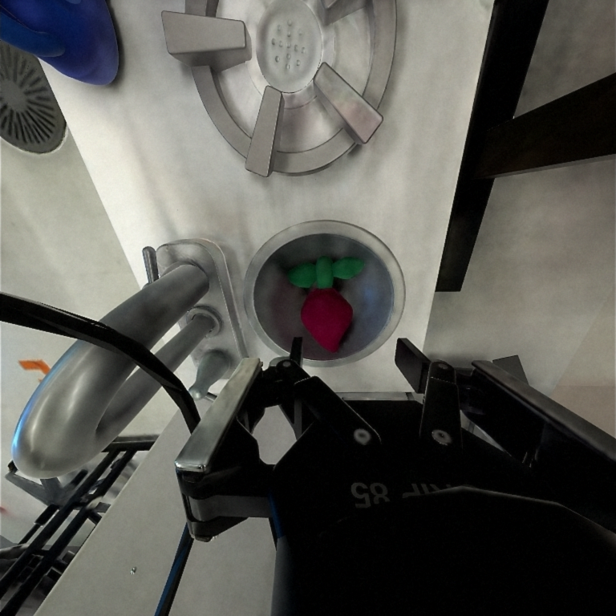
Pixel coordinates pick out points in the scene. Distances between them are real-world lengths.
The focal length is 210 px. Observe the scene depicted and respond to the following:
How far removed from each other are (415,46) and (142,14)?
176mm

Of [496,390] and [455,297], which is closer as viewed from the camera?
[496,390]

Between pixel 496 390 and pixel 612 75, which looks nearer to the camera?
pixel 496 390

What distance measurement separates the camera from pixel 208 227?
0.624 ft

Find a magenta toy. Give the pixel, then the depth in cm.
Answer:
(338, 314), 22.9 cm

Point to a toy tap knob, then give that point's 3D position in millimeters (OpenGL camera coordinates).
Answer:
[206,369], at (-101, -61, -209)

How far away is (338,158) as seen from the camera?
0.155 metres

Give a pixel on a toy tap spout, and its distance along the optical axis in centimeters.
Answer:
[99,392], 6.9 centimeters

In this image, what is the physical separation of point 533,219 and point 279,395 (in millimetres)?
803

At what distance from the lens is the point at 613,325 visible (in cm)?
67.2

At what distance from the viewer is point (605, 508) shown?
2.46 inches

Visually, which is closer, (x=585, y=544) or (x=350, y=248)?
(x=585, y=544)

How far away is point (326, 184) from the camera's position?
0.171 meters

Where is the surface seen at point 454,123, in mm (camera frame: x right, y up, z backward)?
(104, 132, -150)

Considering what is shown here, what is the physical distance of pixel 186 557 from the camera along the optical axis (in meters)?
0.082

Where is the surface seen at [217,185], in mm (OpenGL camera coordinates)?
(-75, 102, -175)

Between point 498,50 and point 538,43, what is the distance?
0.498 feet

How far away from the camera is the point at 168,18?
0.388 feet

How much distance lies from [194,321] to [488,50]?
2.225 ft

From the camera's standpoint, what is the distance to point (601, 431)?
0.070 m
